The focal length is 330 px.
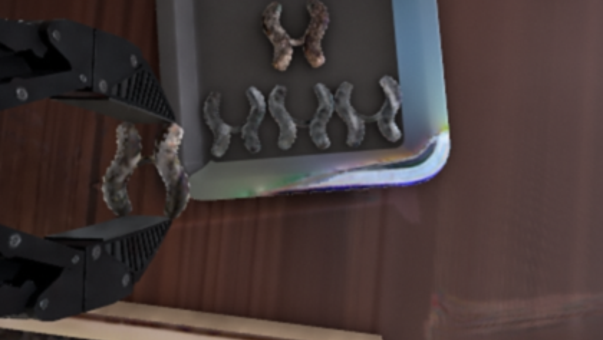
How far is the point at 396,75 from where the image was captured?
9.92 inches

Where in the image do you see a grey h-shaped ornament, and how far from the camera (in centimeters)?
[276, 108], 24.7 centimeters

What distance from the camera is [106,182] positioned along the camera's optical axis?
0.184 metres

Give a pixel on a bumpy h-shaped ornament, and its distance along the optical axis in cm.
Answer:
(180, 191), 18.4 cm

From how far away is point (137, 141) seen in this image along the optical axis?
188 mm

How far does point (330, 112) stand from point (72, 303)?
0.190 m

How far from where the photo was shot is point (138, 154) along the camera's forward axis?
18.8 cm

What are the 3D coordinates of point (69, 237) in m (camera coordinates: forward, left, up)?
(0.131, 0.092, -0.026)

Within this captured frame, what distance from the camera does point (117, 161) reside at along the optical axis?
0.605 feet

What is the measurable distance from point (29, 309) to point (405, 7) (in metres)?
0.270

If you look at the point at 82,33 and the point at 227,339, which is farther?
the point at 227,339

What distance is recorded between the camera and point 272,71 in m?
0.253

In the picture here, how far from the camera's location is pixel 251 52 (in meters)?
0.253

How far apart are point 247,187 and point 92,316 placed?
140mm

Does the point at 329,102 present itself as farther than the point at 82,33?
Yes

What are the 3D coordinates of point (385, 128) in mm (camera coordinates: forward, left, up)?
(243, -61, 32)

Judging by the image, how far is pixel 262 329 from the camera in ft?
0.786

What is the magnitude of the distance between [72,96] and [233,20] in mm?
155
